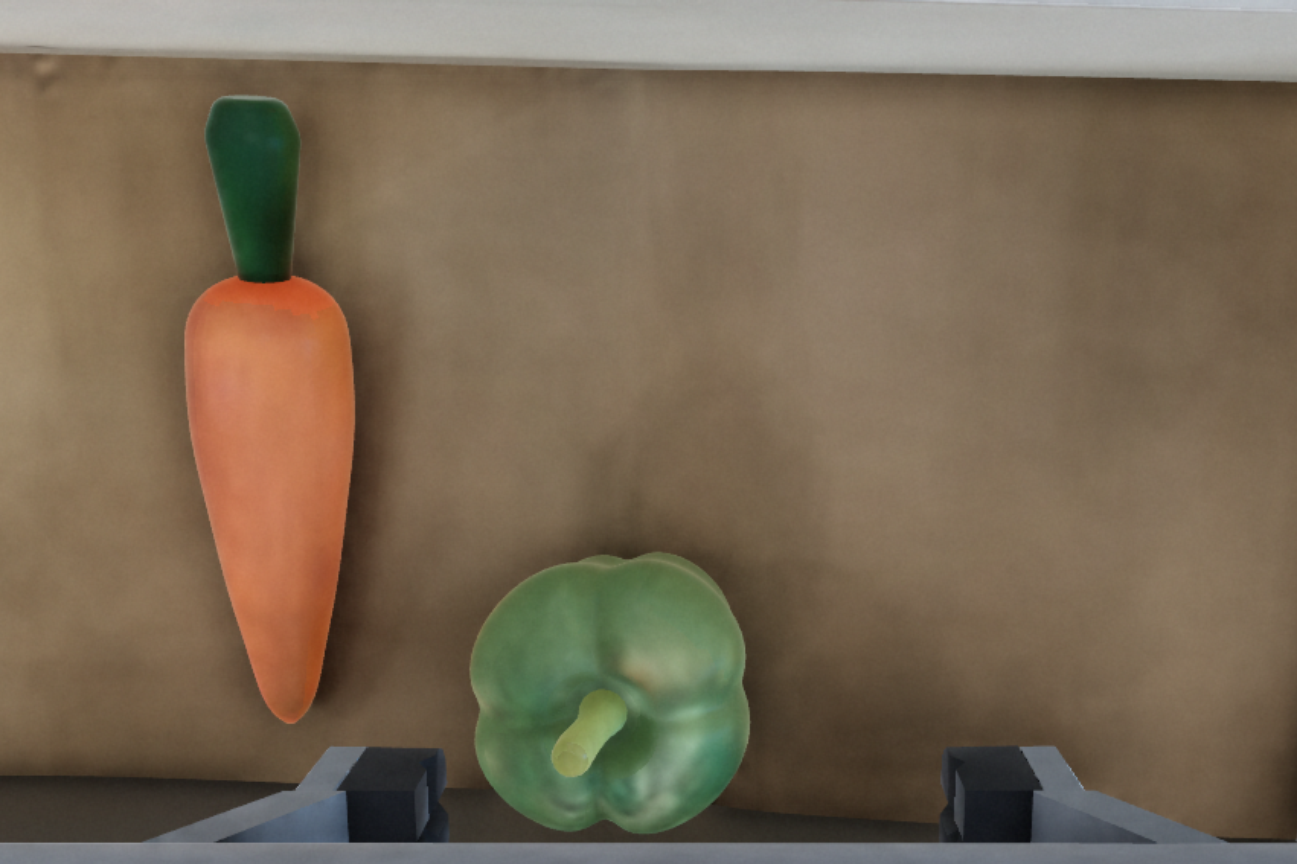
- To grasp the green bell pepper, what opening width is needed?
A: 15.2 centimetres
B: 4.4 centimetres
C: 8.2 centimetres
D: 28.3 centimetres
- B
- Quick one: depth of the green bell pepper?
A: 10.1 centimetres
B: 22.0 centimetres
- B
